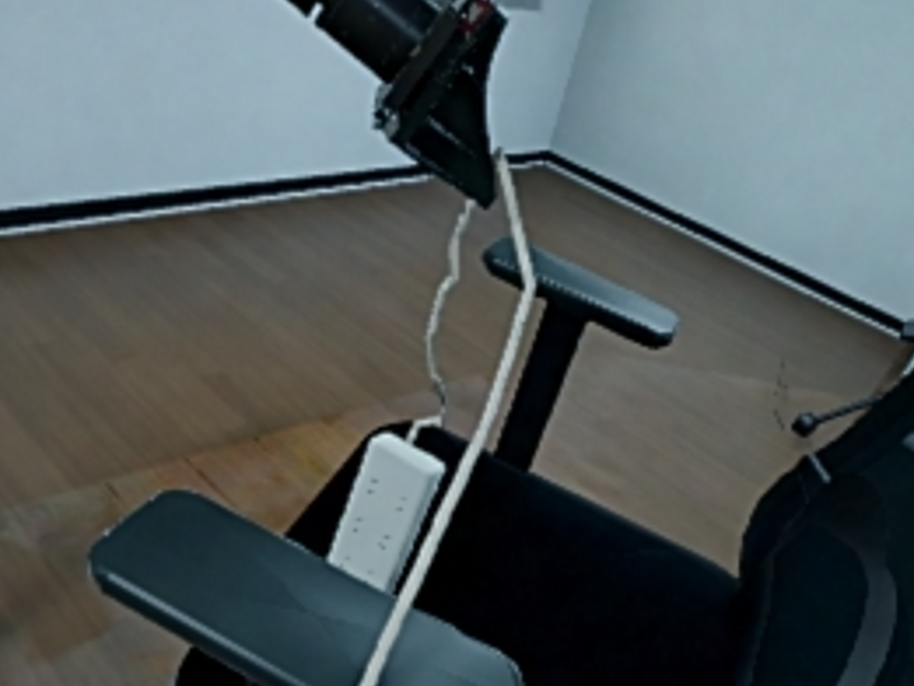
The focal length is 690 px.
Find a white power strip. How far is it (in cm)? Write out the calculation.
Position in the image: (400, 509)
Endpoints: (350, 498), (419, 526)
Span in the image = √((419 − 350)² + (526 − 498)²) = 74 px
Real span ≈ 7.5 cm
Distance from the camera = focal length × real span / span in the image = 690 × 7.5 / 74 = 69.9 cm
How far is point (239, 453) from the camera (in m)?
1.614
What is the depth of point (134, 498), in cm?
143.8
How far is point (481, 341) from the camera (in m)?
2.279
